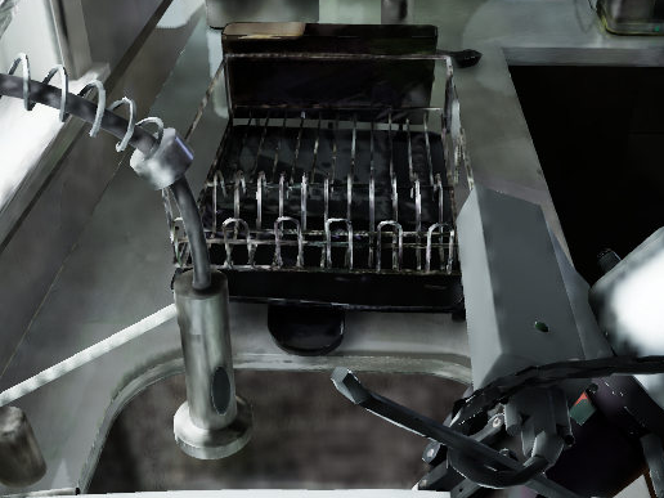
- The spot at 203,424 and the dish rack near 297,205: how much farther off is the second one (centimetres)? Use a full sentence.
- How much farther the dish rack near 297,205 is than the spot at 203,424 from the camera: 49.3 centimeters.
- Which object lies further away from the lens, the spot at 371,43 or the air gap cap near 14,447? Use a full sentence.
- Of the spot at 371,43 and the air gap cap near 14,447, the more distant from the viewpoint is the spot at 371,43.
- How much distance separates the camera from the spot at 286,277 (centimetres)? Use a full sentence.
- The spot at 286,277 is at a depth of 90.8 centimeters.
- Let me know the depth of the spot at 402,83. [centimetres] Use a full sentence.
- The depth at the spot at 402,83 is 116.6 centimeters.
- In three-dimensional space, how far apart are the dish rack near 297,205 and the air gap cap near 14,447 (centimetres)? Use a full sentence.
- In the real scene, the dish rack near 297,205 and the air gap cap near 14,447 are separated by 45.3 centimeters, point to point.
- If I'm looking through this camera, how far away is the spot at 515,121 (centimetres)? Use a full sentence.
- The camera sees the spot at 515,121 at a depth of 135.0 centimeters.
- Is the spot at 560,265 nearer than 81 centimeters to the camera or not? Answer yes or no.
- Yes.
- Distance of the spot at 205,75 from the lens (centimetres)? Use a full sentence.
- The spot at 205,75 appears at a camera distance of 152.6 centimeters.
